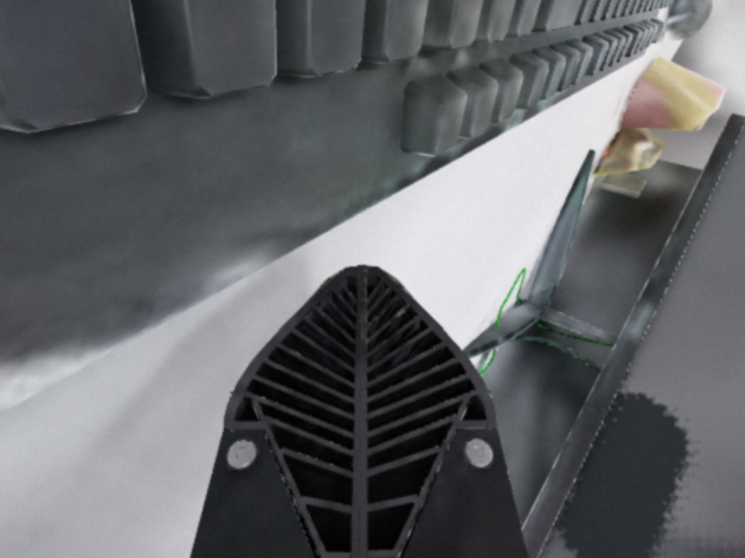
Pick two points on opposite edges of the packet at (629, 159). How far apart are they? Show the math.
Physical span ≈ 5.2 cm
Endpoints: (608, 145), (644, 169)
Span in pixels = √((644 − 608)² + (169 − 145)²) = 43 px
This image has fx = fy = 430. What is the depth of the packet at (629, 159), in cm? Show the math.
Distance from the camera = focal length × physical span / span in pixels = 430 × 5.2 / 43 = 52.0 cm
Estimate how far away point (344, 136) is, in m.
0.093
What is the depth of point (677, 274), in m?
0.415
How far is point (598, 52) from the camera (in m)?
0.206
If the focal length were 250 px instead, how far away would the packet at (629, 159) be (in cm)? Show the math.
Distance from the camera = focal length × physical span / span in pixels = 250 × 5.2 / 43 = 30.2 cm
